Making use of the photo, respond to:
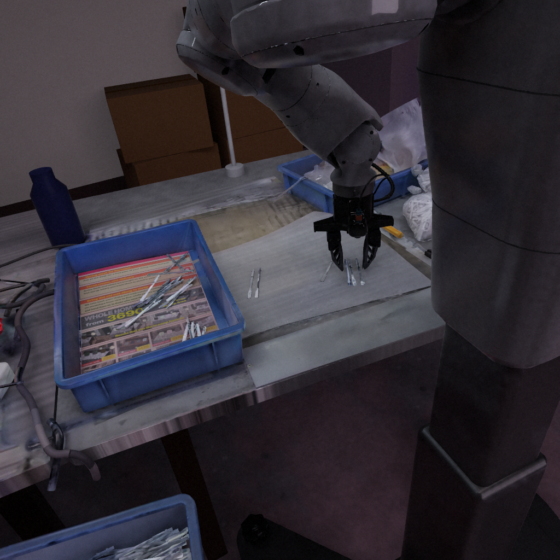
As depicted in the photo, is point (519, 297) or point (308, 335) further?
point (308, 335)

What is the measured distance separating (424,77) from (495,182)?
9.6 cm

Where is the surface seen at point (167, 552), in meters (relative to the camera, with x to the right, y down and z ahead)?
(-0.159, 0.386, 0.632)

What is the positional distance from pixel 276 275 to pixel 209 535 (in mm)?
619

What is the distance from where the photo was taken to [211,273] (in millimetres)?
856

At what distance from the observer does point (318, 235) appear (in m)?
1.051

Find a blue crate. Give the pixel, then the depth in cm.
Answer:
(162, 374), 68.5 cm

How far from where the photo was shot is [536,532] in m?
1.018

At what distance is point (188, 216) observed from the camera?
1.209 meters

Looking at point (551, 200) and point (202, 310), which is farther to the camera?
point (202, 310)

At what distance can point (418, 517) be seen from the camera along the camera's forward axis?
0.689 m

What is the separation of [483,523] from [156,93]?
2445 mm

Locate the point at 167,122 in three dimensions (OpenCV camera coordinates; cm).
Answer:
(-62.9, -88.3, 250.2)

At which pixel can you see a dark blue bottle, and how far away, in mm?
[51, 204], 1050 mm

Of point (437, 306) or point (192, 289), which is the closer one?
point (437, 306)

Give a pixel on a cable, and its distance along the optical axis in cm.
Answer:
[41,430], 61.9 cm

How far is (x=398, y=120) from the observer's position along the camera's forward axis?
128.0 centimetres

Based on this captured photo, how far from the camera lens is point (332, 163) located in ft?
2.478

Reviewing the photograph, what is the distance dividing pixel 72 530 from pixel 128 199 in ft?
3.126

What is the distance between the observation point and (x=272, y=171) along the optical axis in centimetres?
143.2
